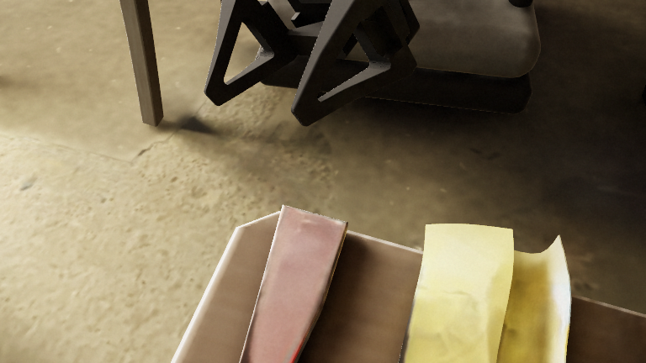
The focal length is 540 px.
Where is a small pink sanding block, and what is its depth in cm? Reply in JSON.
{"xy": [282, 292], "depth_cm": 26.1}
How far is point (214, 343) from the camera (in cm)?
25.3
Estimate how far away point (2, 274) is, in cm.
79.3
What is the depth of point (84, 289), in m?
0.780
